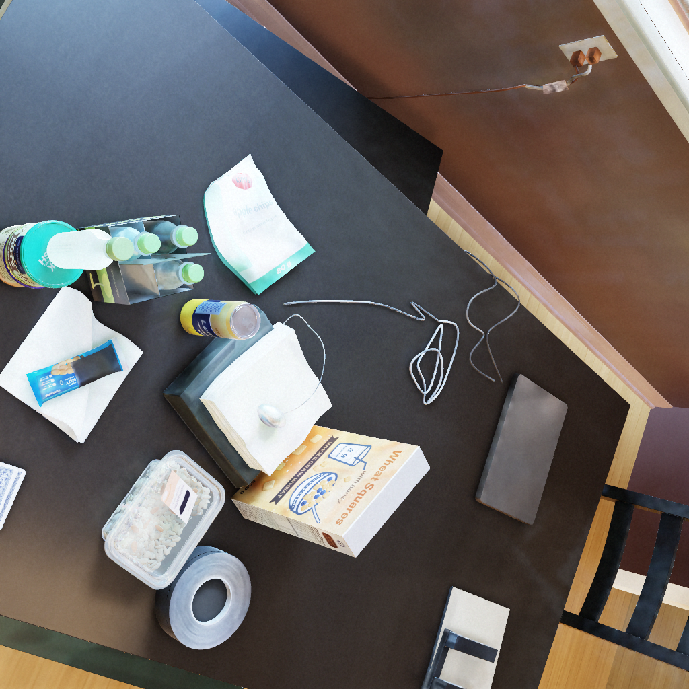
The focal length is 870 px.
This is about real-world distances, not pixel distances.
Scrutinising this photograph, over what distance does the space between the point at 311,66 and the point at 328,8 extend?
1.128ft

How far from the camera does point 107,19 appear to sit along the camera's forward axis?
126.1 centimetres

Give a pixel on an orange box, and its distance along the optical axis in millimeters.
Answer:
(303, 492), 1381 millimeters

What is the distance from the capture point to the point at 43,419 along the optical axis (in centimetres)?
123.8

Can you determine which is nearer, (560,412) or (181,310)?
(181,310)

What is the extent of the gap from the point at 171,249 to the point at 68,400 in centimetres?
26.3

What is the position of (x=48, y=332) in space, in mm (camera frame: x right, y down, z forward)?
(-421, -17, 1230)

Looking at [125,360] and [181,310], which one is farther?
[181,310]

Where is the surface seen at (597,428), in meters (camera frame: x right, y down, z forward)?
(0.639, 0.212, 2.190)

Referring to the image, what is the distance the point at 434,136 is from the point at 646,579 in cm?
135.3

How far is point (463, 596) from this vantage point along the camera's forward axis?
187.5cm

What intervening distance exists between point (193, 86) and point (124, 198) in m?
0.22

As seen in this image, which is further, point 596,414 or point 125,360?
point 596,414

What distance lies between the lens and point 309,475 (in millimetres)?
1412

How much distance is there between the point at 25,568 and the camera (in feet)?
4.05

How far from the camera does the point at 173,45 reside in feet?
4.38

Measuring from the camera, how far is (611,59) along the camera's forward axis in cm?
192.9

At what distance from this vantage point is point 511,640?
6.602 ft
